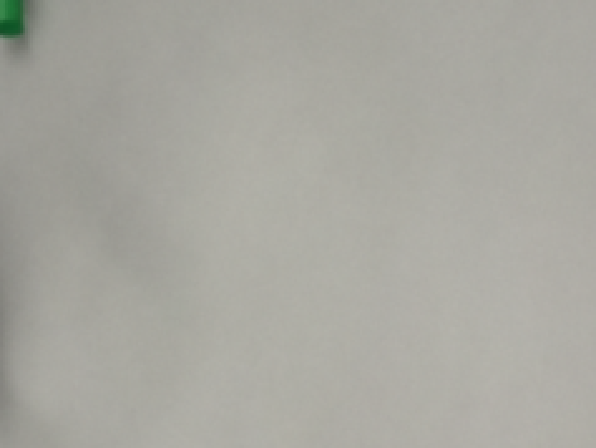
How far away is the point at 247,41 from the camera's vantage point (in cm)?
38.9

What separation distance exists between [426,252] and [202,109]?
3.29 inches

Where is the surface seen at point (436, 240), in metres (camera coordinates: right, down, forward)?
(0.024, 0.003, 0.330)

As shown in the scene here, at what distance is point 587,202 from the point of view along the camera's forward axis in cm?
30.4

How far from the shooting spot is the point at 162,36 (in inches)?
16.37

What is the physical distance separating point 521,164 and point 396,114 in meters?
0.036

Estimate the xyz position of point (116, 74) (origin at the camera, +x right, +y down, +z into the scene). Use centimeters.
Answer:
(-4.2, -3.5, 42.7)

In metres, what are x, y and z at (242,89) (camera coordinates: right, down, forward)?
(-0.012, -0.028, 0.387)

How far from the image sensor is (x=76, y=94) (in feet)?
1.442

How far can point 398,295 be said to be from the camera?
0.335 meters

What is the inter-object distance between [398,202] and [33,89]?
0.479ft

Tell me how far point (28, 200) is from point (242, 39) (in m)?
0.083

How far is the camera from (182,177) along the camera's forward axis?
0.397 metres

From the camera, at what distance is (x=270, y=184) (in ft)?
1.220

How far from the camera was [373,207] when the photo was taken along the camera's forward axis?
0.346 metres

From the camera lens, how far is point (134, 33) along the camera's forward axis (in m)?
0.425

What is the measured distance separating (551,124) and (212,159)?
0.317ft
